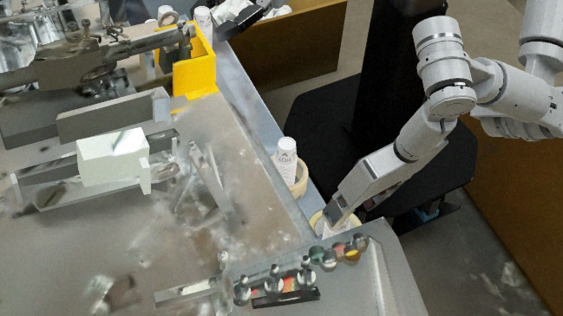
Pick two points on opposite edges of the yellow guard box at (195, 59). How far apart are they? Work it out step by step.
Actual size: about 7.7 cm
Opposite edges: (176, 62), (215, 58)
Apparent size = sqrt((215 - 176)^2 + (62 - 58)^2) = 39 px
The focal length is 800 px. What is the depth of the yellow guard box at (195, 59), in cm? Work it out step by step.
Depth = focal length * actual size / apparent size = 800 * 7.7 / 39 = 157.9 cm
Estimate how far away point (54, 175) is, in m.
1.34
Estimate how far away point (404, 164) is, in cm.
120.5
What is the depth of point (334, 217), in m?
1.36
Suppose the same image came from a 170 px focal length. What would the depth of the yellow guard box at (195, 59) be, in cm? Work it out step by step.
Depth = focal length * actual size / apparent size = 170 * 7.7 / 39 = 33.6 cm
